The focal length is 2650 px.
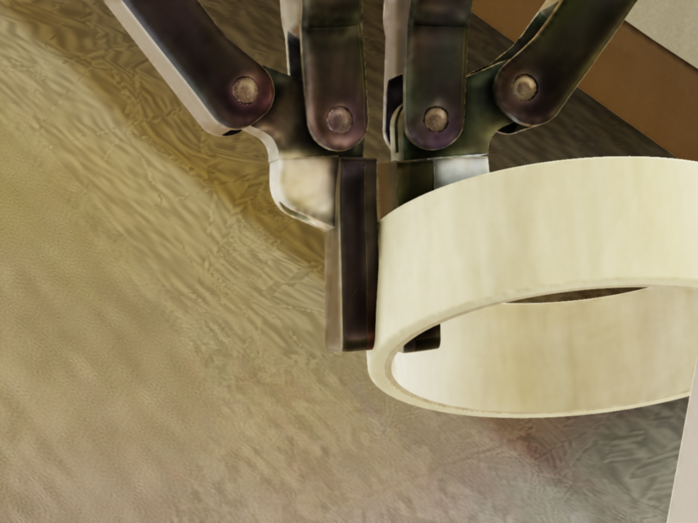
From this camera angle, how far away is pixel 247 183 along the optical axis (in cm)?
235.7

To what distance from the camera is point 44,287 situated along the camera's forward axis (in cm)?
219.3

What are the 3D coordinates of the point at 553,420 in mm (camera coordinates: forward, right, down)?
(2090, 161, 126)

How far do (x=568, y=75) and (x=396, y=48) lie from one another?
35mm

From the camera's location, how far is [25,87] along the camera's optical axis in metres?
2.469

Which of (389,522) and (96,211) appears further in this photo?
(96,211)

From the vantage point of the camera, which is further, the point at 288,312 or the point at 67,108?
the point at 67,108

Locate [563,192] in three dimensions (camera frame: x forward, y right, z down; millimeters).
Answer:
(494, 40, -13)

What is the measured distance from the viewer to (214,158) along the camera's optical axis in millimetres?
2389

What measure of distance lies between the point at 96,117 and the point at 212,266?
264mm

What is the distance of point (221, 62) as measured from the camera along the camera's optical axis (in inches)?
20.08

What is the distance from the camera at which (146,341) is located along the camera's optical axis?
7.017 ft

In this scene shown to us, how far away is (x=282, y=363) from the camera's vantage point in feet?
6.983

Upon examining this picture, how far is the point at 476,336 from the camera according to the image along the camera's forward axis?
564mm

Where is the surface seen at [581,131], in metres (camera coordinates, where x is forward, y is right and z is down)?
(2.481, 0.218, -0.122)

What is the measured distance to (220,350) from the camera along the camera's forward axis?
2.136 metres

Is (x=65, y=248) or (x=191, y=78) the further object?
(x=65, y=248)

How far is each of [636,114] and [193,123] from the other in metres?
0.534

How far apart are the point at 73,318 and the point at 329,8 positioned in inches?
65.57

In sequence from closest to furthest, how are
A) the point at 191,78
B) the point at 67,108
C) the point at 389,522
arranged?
the point at 191,78
the point at 389,522
the point at 67,108

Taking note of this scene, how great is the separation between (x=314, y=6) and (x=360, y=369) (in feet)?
5.333

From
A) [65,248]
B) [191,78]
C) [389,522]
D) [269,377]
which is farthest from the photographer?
[65,248]

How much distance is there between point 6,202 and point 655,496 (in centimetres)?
64.2
